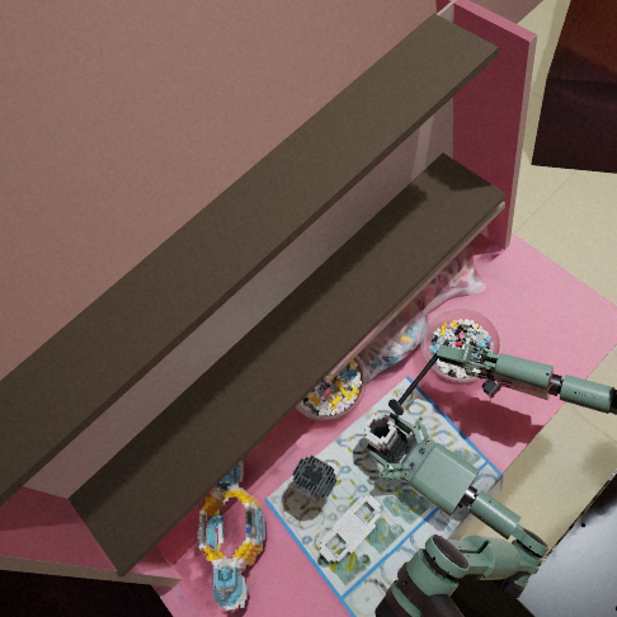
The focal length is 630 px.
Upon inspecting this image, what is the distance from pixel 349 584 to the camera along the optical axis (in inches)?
47.31

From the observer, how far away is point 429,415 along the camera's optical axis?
1.302m

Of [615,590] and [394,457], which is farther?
[615,590]

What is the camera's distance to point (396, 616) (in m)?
0.875

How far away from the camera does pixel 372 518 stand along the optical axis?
1228 millimetres

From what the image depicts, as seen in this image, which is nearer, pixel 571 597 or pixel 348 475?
pixel 348 475

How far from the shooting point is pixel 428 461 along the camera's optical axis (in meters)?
1.185

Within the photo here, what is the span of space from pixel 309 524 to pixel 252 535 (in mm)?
116

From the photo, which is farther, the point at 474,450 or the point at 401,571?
the point at 474,450

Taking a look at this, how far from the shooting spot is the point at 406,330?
1.322 metres

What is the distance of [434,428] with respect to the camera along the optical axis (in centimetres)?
128.9

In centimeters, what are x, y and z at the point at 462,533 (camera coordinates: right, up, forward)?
(31.9, -46.3, 130.4)

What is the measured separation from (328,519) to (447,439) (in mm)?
284

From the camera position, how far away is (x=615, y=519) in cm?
153.6

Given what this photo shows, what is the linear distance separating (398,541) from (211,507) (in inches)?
14.43

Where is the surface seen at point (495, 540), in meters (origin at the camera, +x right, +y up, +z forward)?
(0.295, -0.364, 0.993)

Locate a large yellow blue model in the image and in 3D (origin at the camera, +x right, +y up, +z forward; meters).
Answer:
(229, 590), at (-0.141, -0.508, 1.171)

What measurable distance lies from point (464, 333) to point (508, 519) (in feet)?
1.276

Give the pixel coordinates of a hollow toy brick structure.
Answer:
(394, 439)
